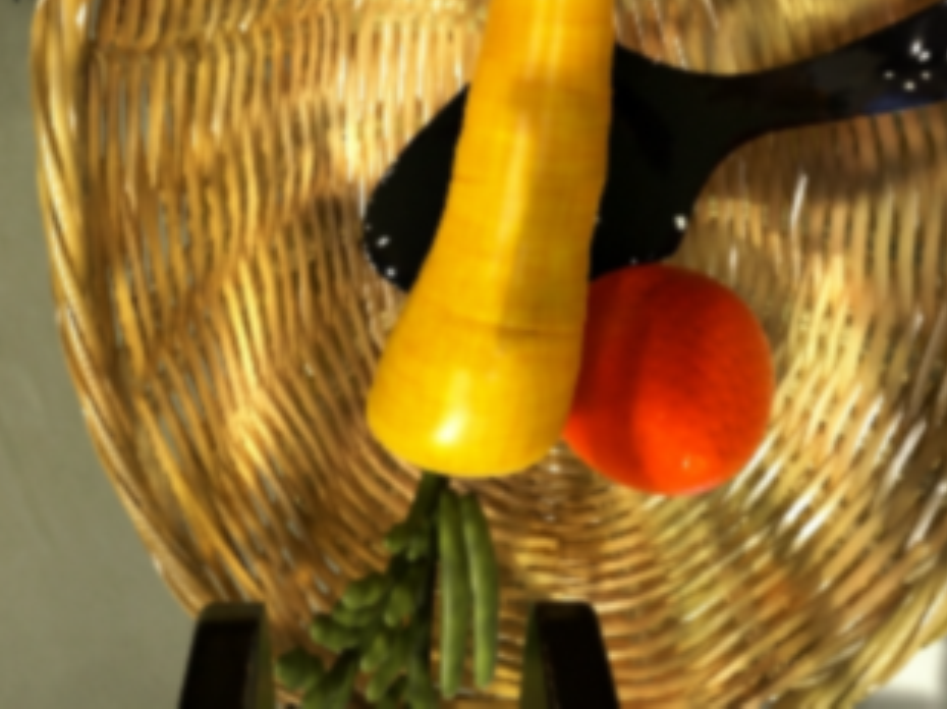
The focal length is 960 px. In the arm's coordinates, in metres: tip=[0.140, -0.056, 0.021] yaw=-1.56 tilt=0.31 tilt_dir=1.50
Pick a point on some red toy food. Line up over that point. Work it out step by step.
Red toy food: at (655, 365)
Going straight down, the gripper lands at: (509, 356)
Offset right in the image: about 0.024 m
Offset up in the image: about -0.006 m
Image right, in the arm's axes = (cos(yaw), sin(yaw)) = (cos(-1.56), sin(-1.56)) = (0.011, -1.000)
Image up, in the arm's axes = (-sin(yaw), cos(yaw)) = (1.000, 0.011)
Move = offset right * image right + offset up * image up = 0.024 * (0.011, -1.000) + (-0.006) * (1.000, 0.011) = (-0.006, -0.024) m
Target = tip + move = (0.140, -0.056) + (-0.006, -0.024) = (0.134, -0.080) m
Length of the move = sqrt((-0.006)^2 + (-0.024)^2) = 0.025 m
Lined up before the move (within 0.02 m)? 0.025 >= 0.02, so no
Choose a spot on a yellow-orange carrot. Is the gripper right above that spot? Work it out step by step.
Yellow-orange carrot: at (481, 304)
Going straight down, the gripper lands at: (509, 356)
Offset right in the image: about -0.006 m
Offset up in the image: about 0.007 m
Image right, in the arm's axes = (cos(yaw), sin(yaw)) = (cos(-1.56), sin(-1.56)) = (0.011, -1.000)
Image up, in the arm's axes = (-sin(yaw), cos(yaw)) = (1.000, 0.011)
Move = offset right * image right + offset up * image up = -0.006 * (0.011, -1.000) + 0.007 * (1.000, 0.011) = (0.007, 0.006) m
Target = tip + move = (0.140, -0.056) + (0.007, 0.006) = (0.147, -0.050) m
Length of the move = sqrt(0.007^2 + 0.006^2) = 0.009 m
Lined up (within 0.02 m)? 0.009 < 0.02, so yes
